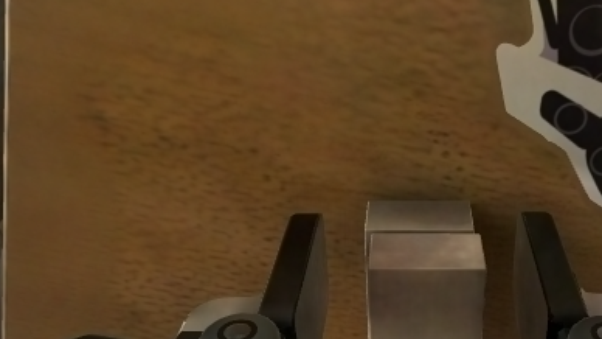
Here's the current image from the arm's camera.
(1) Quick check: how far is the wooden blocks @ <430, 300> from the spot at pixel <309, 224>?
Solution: 3.0 cm.
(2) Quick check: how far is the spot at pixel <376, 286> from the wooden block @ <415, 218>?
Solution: 2.2 cm.
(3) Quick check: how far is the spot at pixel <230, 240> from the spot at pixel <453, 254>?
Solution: 6.0 cm.
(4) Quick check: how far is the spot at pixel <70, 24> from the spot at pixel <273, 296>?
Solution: 7.9 cm.
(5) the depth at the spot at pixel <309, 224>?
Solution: 13.5 cm.
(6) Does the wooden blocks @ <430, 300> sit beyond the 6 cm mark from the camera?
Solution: Yep.
